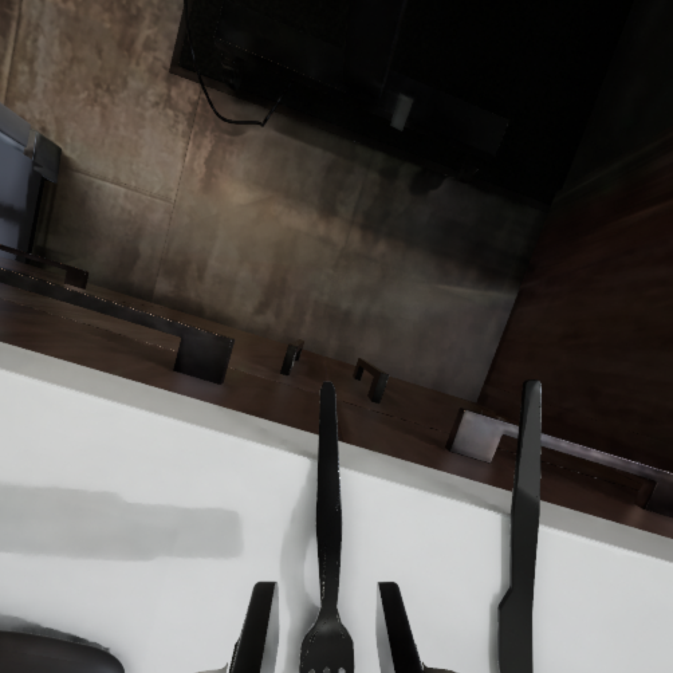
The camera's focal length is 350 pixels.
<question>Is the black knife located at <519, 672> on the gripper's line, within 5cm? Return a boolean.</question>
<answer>false</answer>
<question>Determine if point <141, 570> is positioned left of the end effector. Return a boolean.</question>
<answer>true</answer>
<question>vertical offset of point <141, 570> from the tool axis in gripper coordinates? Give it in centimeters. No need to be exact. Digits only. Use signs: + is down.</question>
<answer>1</answer>
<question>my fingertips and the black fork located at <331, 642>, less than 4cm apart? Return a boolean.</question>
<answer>false</answer>
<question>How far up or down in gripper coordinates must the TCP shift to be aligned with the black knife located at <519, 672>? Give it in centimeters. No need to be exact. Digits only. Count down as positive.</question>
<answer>6</answer>
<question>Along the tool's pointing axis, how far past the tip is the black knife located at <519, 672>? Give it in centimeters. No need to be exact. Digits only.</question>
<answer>3</answer>
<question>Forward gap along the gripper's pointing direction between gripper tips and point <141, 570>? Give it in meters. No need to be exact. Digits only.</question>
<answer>0.03</answer>
